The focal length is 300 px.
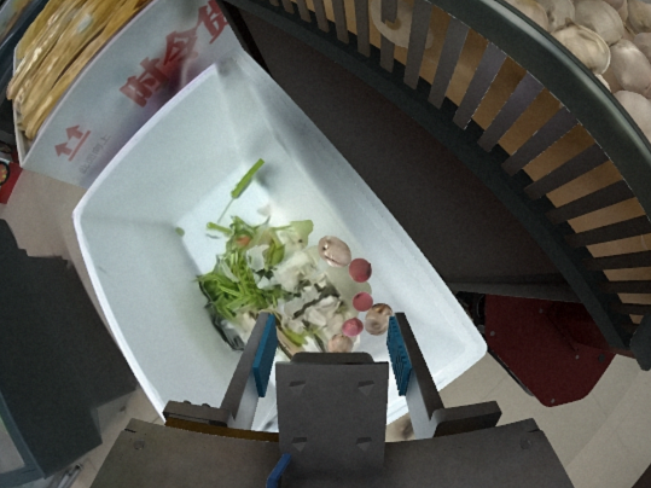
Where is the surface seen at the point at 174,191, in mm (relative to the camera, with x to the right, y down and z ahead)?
(-339, -120, 612)

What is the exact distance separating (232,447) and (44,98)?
0.70 meters

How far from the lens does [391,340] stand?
0.16 m

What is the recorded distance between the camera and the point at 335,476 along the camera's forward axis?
6.3 cm

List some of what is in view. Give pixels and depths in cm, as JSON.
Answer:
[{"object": "garlic bulb", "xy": [376, 314], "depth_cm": 55.7}, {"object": "green vegetable scraps", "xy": [239, 288], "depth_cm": 63.4}]

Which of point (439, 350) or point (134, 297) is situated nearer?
point (439, 350)

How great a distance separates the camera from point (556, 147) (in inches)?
6.16

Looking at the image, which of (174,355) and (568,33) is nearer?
(568,33)

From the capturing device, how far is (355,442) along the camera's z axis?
6.4 centimetres

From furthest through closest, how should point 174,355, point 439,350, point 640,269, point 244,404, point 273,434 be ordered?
point 174,355 > point 439,350 > point 640,269 > point 244,404 > point 273,434

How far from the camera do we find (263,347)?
140 mm

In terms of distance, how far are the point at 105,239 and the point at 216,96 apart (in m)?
0.35

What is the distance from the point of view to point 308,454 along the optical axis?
2.51 inches

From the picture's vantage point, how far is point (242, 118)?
0.57 metres

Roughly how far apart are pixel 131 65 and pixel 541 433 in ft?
2.18

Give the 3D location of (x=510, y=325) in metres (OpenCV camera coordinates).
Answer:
(0.468, 0.203, 0.643)

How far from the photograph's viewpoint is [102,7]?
33.9 cm

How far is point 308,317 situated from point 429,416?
51.6 cm
